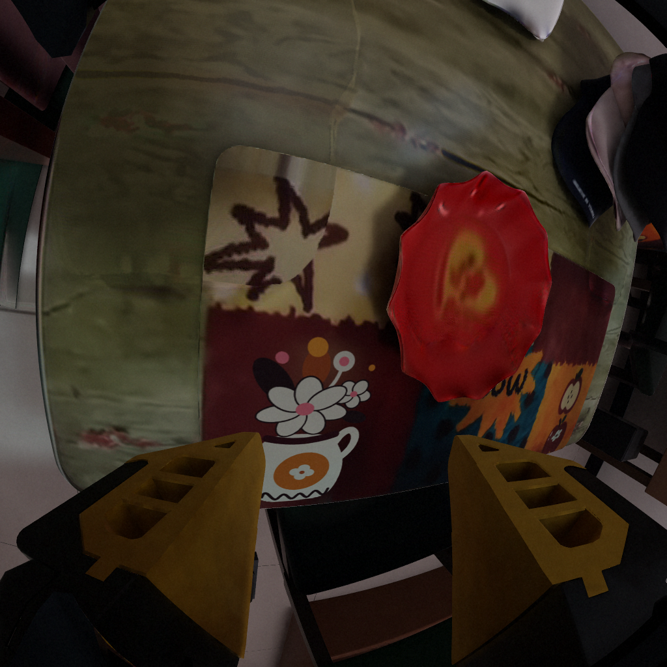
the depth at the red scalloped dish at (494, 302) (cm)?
31.5 cm.
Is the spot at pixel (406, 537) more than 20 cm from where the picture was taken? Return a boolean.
True
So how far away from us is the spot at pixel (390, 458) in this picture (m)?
0.324 m.
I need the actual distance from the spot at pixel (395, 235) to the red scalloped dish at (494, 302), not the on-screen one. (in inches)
5.3 in.
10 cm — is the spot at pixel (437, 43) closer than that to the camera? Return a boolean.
False
